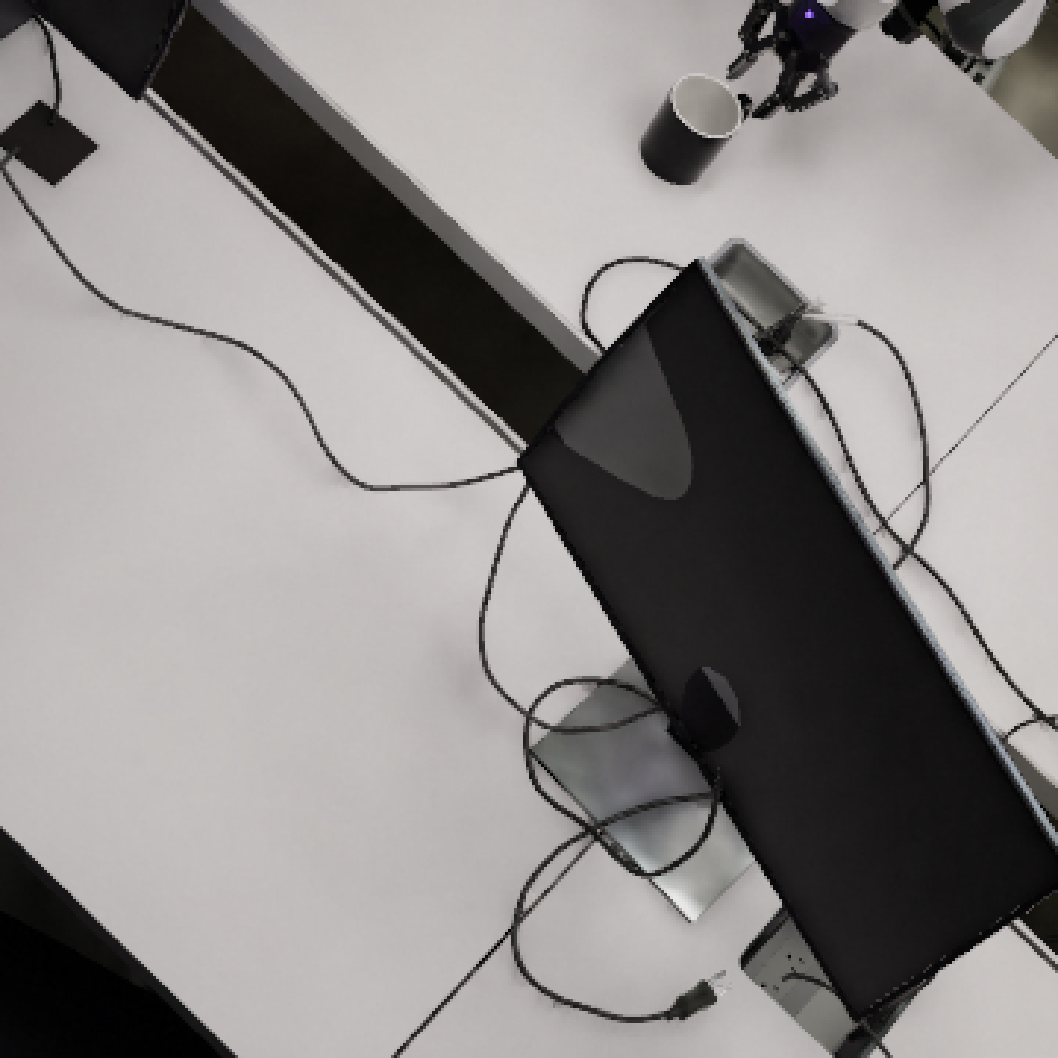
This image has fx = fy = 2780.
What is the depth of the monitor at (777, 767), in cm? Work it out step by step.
True size ≈ 60.9 cm
Endpoints: (558, 408), (912, 987)
Size in the image = sqrt((912 - 558)^2 + (987 - 408)^2) = 679 px
Distance = focal length * true size / size in the image = 2780 * 60.9 / 679 = 249.3 cm
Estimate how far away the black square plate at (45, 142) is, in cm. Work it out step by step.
True size ≈ 7.4 cm
Endpoints: (17, 120), (75, 167)
Size in the image = sqrt((75 - 17)^2 + (167 - 120)^2) = 75 px
Distance = focal length * true size / size in the image = 2780 * 7.4 / 75 = 274.3 cm
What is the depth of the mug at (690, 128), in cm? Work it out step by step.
True size ≈ 12.5 cm
Endpoints: (658, 178), (722, 82)
Size in the image = sqrt((722 - 658)^2 + (178 - 82)^2) = 115 px
Distance = focal length * true size / size in the image = 2780 * 12.5 / 115 = 302.2 cm
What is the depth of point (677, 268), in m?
2.989
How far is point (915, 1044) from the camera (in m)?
2.684
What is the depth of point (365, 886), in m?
2.543
